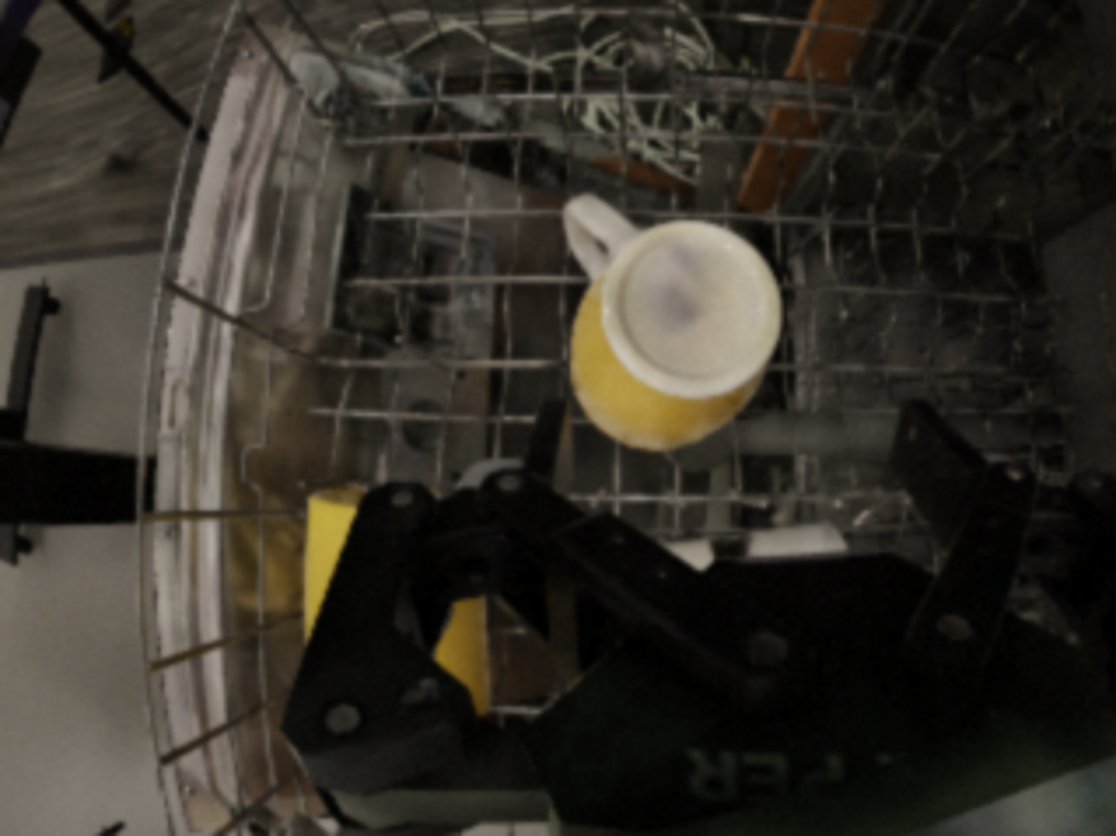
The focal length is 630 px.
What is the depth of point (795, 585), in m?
0.089
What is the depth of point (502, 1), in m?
1.071
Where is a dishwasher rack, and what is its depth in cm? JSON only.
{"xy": [1100, 278], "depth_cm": 30.9}
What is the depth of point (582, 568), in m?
0.085
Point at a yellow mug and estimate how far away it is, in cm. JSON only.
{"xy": [676, 323], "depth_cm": 21.4}
